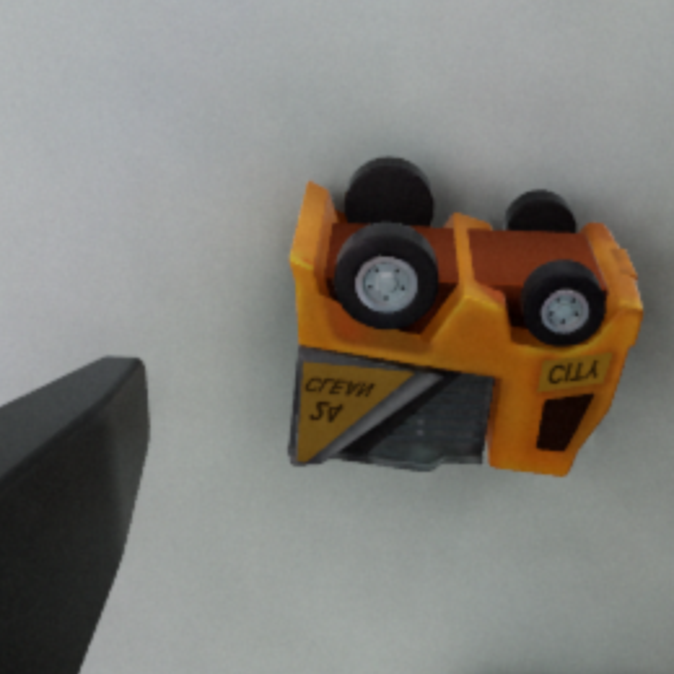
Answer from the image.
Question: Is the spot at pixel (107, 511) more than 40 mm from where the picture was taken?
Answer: Yes

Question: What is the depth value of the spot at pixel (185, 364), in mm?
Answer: Roughly 160 mm

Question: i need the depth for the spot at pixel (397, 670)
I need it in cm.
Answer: Roughly 18.5 cm

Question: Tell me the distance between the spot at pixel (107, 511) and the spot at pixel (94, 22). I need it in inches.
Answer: Roughly 2.8 in

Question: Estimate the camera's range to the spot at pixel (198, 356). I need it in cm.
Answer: Roughly 15.9 cm

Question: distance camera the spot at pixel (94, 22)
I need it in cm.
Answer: Roughly 13.8 cm

